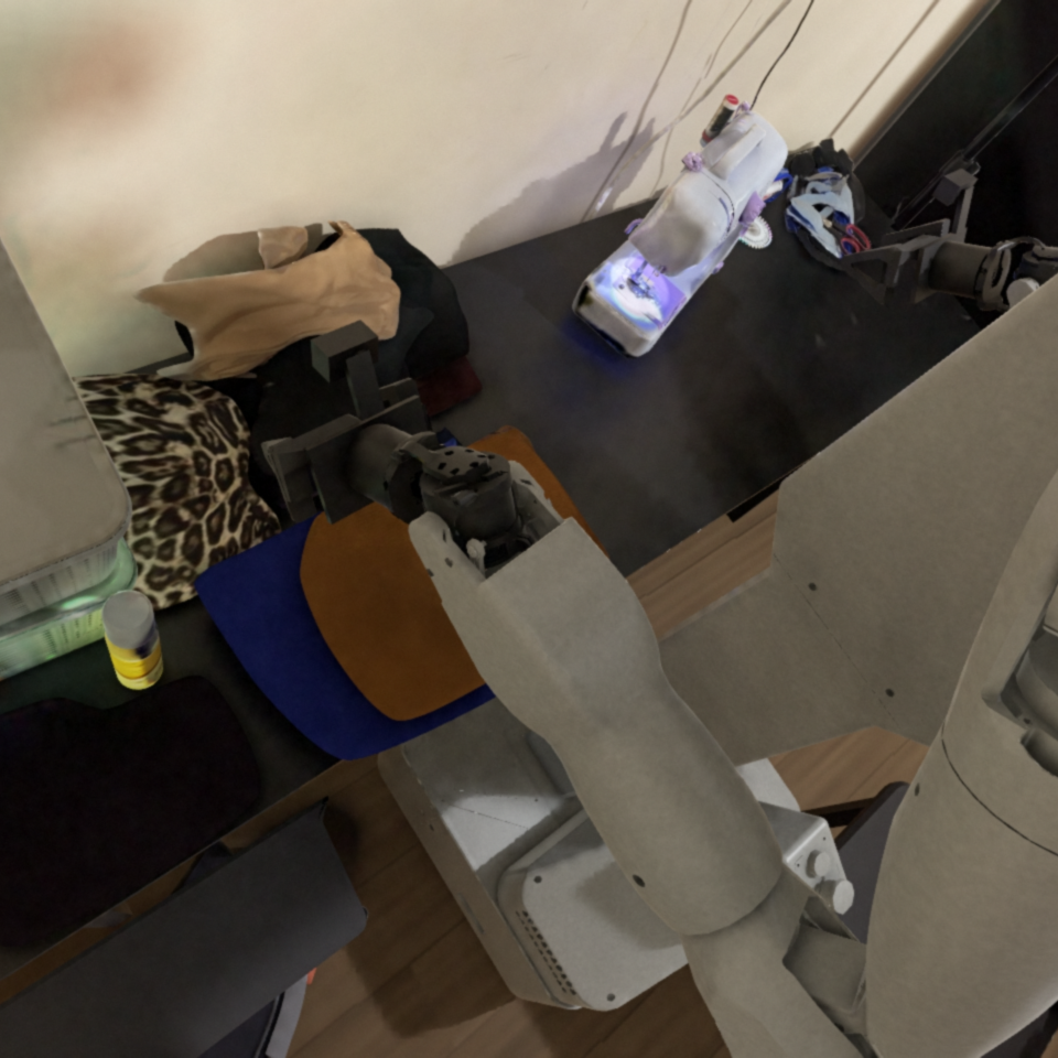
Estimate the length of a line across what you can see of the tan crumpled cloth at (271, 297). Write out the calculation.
Real span ≈ 21.4 cm
Edge pixels: (183, 324), (387, 264)
Span in pixels = √((387 − 183)² + (324 − 264)²) = 213 px
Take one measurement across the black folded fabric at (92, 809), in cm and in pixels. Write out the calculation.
Real span ≈ 17.3 cm
Edge pixels: (39, 701), (133, 890)
Span in pixels = √((133 − 39)² + (890 − 701)²) = 211 px
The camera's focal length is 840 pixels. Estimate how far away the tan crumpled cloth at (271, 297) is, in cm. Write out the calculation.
Depth = focal length × real span ÷ span in pixels = 840 × 21.4 ÷ 213 = 84.4 cm
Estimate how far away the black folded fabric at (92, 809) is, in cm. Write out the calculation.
Depth = focal length × real span ÷ span in pixels = 840 × 17.3 ÷ 211 = 68.9 cm
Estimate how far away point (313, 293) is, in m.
0.812
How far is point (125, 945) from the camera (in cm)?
93.0
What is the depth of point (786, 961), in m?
0.574
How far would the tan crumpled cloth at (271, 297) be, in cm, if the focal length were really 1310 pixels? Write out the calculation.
Depth = focal length × real span ÷ span in pixels = 1310 × 21.4 ÷ 213 = 131.6 cm
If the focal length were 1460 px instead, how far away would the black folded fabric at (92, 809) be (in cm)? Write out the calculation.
Depth = focal length × real span ÷ span in pixels = 1460 × 17.3 ÷ 211 = 119.7 cm
